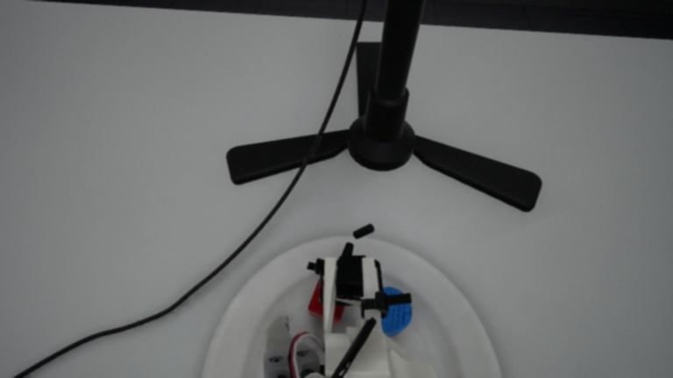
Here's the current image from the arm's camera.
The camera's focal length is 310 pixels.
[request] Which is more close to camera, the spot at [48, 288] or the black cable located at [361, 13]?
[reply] black cable located at [361, 13]
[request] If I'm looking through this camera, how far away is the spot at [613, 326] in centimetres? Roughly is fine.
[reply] 20
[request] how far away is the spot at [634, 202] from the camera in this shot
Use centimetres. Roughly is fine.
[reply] 25
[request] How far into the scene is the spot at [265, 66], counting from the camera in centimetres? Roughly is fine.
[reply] 35
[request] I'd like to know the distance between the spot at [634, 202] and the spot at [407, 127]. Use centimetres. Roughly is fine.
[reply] 19
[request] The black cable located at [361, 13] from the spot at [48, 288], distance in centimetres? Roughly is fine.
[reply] 27
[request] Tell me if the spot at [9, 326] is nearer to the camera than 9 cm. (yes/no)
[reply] no
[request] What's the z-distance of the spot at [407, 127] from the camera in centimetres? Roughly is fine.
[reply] 28
